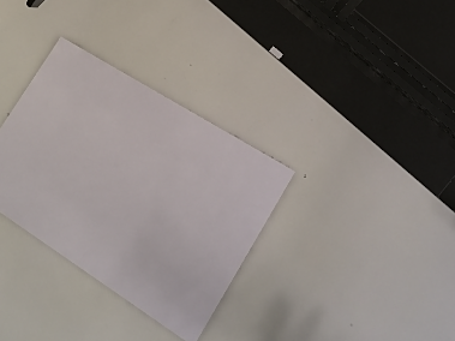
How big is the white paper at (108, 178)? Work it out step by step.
Real span ≈ 29.5 cm
Edge pixels: (6, 119), (244, 258)
Apparent span = √((244 − 6)² + (258 − 119)²) = 276 px
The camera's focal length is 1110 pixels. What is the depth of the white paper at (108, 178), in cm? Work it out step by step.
Depth = focal length × real span ÷ apparent span = 1110 × 29.5 ÷ 276 = 118.6 cm
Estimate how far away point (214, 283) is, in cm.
117.1
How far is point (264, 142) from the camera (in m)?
1.21
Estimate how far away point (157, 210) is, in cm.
118.3
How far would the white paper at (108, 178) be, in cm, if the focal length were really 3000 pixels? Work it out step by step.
Depth = focal length × real span ÷ apparent span = 3000 × 29.5 ÷ 276 = 320.7 cm
